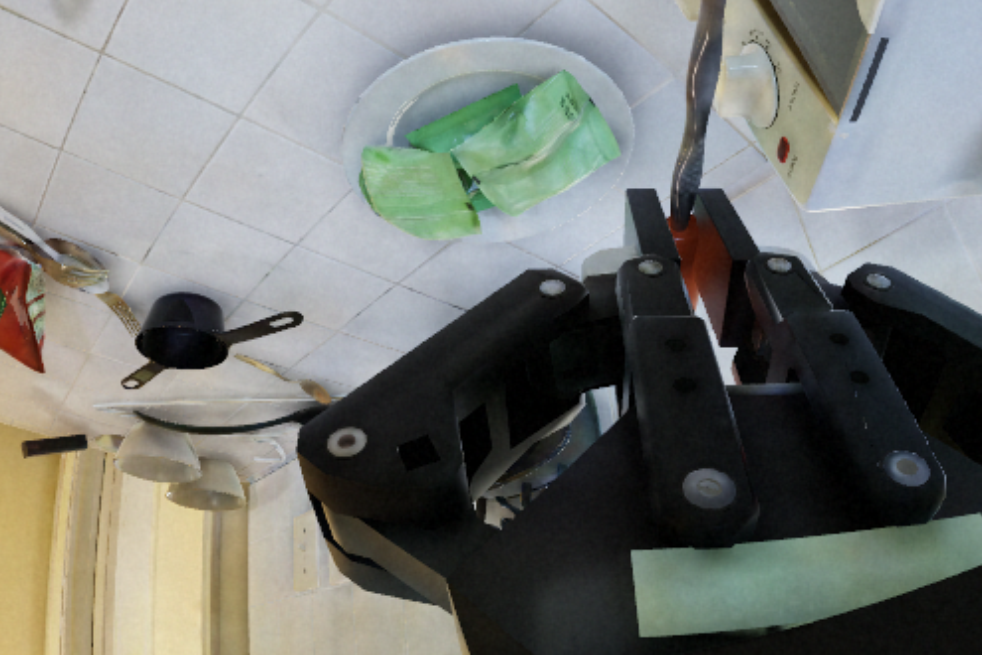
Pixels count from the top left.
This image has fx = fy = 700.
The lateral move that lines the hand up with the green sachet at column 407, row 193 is 129 millimetres to the left.
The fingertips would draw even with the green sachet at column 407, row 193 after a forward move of 290 millimetres.
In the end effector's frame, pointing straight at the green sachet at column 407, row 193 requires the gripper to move down.
